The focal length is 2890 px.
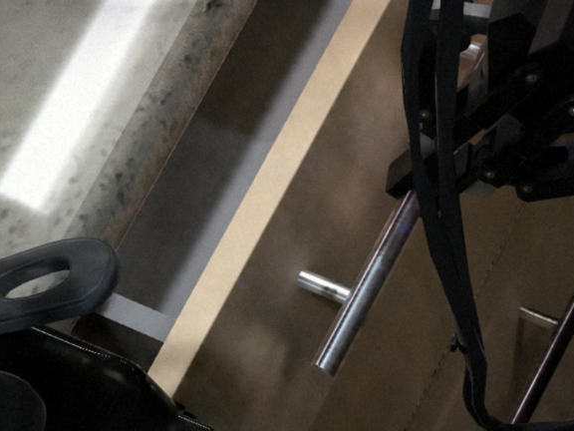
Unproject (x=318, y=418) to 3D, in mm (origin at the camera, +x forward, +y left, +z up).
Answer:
(1593, -17, -112)

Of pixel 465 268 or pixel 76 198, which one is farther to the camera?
pixel 76 198

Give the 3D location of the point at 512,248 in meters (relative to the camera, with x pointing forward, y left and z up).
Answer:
(1.726, -0.135, -0.020)

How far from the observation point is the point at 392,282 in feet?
5.289

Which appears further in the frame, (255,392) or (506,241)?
(506,241)

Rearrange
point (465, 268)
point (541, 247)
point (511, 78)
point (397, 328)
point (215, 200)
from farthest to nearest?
1. point (541, 247)
2. point (397, 328)
3. point (215, 200)
4. point (511, 78)
5. point (465, 268)

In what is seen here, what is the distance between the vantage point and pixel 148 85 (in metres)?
1.303

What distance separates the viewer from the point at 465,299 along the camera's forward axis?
118.4 centimetres

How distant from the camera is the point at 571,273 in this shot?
5.926 feet

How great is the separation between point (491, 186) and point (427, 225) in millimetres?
161

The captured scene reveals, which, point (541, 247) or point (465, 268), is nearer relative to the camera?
point (465, 268)

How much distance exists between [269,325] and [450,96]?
0.712 feet

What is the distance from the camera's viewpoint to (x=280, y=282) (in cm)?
132.1

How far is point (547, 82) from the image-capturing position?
4.176 feet

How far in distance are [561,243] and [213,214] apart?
16.34 inches

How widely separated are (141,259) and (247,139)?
80 millimetres

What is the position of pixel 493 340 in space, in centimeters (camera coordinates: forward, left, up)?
(174.6, -12.5, -7.6)

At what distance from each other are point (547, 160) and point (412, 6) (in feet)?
0.708

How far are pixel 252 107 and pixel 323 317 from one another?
13.0 centimetres

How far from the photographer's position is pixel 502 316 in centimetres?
174.5

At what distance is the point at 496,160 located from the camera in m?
1.302

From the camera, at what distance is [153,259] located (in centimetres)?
142.2

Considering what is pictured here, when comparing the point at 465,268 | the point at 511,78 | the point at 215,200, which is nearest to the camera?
the point at 465,268
